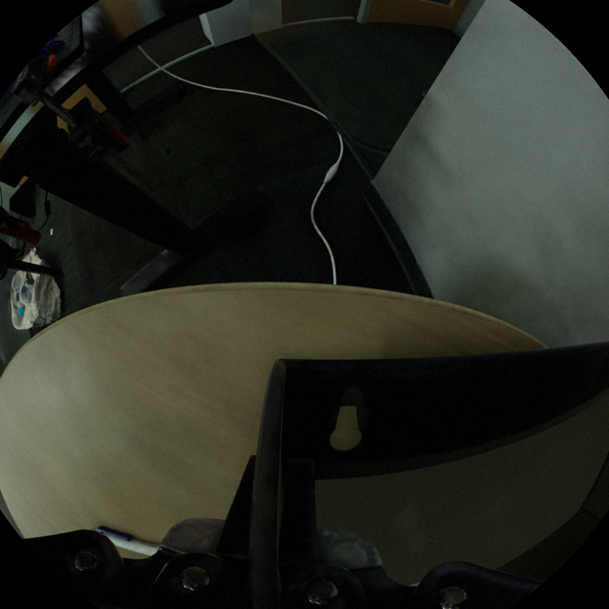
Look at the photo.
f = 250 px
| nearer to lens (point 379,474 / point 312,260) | Point 379,474 |
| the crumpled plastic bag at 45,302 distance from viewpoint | 72.2 cm |
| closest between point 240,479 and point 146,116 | Point 240,479 |
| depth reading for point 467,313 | 10.9 cm |
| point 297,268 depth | 84.6 cm |
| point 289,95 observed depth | 85.9 cm |
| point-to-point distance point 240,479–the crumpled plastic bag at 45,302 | 131.4 cm |
